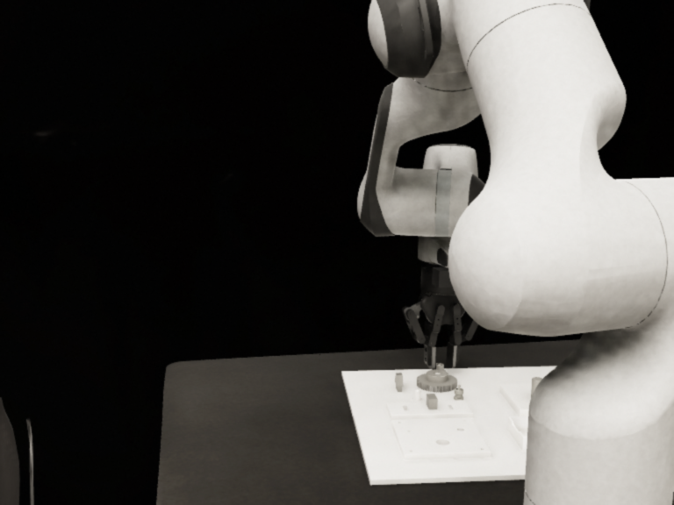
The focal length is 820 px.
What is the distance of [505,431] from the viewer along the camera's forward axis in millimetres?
1103

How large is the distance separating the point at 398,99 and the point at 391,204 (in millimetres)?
183

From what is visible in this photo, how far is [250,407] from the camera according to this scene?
1.203 meters

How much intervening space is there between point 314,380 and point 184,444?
29.6 cm

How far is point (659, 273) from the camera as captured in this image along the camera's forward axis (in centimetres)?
55.5

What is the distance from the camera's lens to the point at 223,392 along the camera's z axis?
1261 millimetres

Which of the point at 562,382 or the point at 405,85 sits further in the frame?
the point at 405,85

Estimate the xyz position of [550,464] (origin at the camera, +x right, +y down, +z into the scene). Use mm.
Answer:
(158, 157, 606)

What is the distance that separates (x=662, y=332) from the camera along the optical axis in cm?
58.4

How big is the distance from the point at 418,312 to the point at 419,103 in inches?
16.10

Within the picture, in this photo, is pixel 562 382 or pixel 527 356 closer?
pixel 562 382

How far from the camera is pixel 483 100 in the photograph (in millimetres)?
661

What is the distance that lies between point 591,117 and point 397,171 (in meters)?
0.570

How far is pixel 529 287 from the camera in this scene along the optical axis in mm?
529

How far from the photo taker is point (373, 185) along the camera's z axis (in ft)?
3.658

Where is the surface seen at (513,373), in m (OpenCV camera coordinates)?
(0.288, 0.196, 1.333)

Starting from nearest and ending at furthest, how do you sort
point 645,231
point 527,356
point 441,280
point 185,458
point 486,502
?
point 645,231, point 486,502, point 185,458, point 441,280, point 527,356
